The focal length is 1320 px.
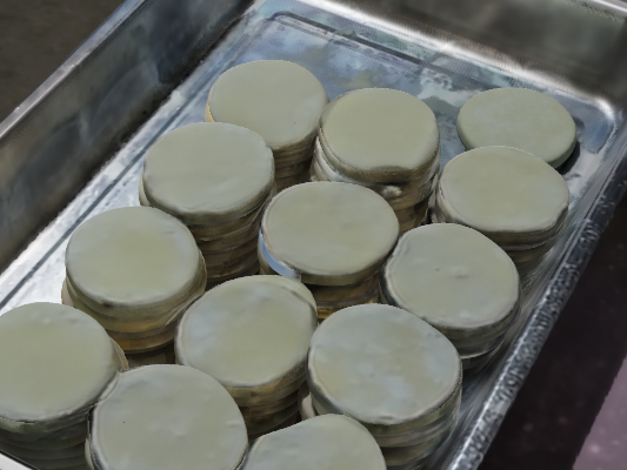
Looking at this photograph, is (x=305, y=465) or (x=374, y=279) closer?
(x=305, y=465)

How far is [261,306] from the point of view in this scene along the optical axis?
2.215ft

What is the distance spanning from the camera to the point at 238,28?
912 millimetres

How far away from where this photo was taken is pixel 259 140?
2.417 ft

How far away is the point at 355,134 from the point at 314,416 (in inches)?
6.96

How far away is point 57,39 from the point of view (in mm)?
2077

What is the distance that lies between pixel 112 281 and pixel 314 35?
30.3cm

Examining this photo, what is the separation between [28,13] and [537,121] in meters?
1.439

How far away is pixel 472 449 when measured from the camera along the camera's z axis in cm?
61.7

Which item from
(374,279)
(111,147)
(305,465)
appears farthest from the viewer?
(111,147)

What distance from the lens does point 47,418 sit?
60.7 cm

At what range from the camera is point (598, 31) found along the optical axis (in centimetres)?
85.6

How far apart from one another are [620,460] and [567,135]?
0.230 meters

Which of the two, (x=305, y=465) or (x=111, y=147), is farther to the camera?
(x=111, y=147)

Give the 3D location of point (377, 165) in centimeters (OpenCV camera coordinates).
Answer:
(3.5, -3.8, 72.9)

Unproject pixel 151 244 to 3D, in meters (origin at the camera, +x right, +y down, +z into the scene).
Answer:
(-0.085, 0.005, 0.690)

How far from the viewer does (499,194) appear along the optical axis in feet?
2.411
